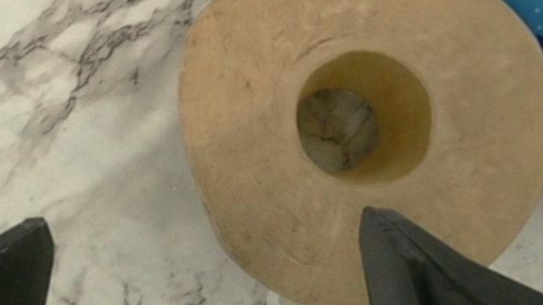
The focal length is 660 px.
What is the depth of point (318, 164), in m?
0.297
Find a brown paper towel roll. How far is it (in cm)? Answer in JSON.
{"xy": [472, 181], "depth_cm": 19.1}
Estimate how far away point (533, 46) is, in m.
0.195
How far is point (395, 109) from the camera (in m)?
0.249
